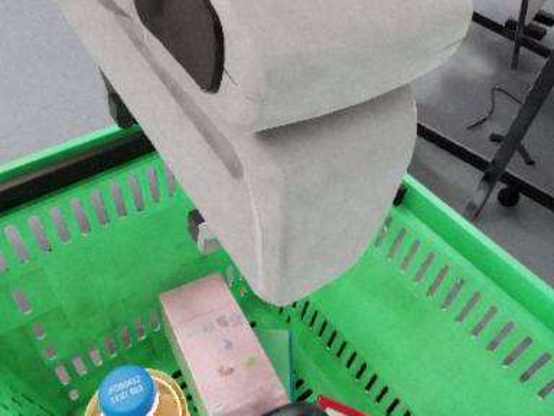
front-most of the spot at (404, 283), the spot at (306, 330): The spot at (404, 283).
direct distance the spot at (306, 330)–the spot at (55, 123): 151 centimetres.
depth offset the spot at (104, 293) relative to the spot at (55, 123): -132 centimetres.
